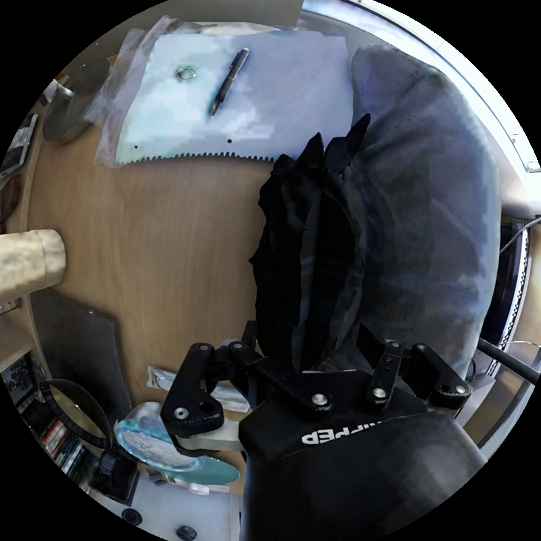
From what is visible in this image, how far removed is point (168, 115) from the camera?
163 mm

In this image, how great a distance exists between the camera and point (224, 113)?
17.8cm

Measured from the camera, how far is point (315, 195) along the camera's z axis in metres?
0.128

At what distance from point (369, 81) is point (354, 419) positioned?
28.6 centimetres

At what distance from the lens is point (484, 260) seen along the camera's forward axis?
0.362 ft

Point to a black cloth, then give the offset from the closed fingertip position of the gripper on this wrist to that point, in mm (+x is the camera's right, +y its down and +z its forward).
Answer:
(301, 237), offset (-13, -68, -45)

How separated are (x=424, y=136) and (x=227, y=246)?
0.252 meters

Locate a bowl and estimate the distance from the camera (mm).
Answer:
[92,408], 195 mm

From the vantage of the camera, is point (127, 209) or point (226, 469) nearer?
point (127, 209)

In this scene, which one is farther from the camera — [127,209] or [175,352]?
[175,352]

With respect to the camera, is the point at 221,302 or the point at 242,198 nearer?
the point at 242,198

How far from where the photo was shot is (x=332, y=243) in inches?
5.39

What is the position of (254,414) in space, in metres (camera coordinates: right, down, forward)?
(-0.006, 0.053, 0.060)

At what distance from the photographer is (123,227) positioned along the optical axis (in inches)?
8.13

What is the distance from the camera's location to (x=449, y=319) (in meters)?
0.138

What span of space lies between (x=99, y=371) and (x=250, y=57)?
53.8 centimetres

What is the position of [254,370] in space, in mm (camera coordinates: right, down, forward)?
(-7, 45, 82)

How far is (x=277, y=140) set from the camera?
0.634 feet

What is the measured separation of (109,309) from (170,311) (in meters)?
0.108
